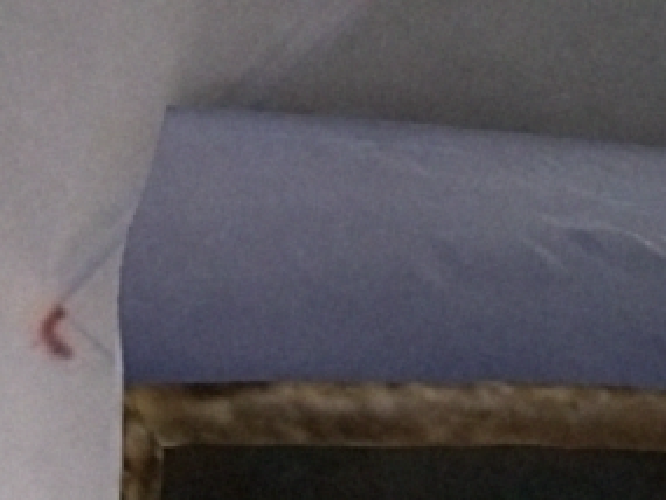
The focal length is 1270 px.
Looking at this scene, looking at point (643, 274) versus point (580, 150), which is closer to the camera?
point (643, 274)

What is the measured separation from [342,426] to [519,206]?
84 millimetres

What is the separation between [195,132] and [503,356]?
0.129 m

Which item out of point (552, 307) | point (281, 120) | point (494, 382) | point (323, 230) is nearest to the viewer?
point (494, 382)

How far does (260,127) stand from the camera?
0.752 feet

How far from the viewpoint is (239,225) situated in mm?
146

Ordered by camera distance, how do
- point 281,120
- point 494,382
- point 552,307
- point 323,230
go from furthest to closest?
point 281,120 > point 323,230 > point 552,307 > point 494,382

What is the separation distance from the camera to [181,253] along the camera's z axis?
0.429 feet

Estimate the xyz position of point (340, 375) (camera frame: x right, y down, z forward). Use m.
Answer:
(0.001, 0.009, 0.091)

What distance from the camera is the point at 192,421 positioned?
9.0cm

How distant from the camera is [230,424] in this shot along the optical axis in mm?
90

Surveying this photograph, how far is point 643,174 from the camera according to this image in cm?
22.2

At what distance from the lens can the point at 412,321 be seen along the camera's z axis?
0.106m

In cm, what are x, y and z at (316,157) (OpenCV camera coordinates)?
(-0.3, -1.4, 20.2)

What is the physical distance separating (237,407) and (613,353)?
3.1 cm

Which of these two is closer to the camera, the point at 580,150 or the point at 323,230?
the point at 323,230

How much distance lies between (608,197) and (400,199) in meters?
0.037

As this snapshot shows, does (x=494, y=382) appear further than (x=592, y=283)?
No

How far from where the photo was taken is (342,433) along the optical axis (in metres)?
0.090

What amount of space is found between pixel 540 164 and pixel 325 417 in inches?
5.36

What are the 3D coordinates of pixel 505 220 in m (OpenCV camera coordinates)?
(0.021, -0.003, 0.155)

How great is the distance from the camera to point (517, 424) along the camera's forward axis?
93 mm
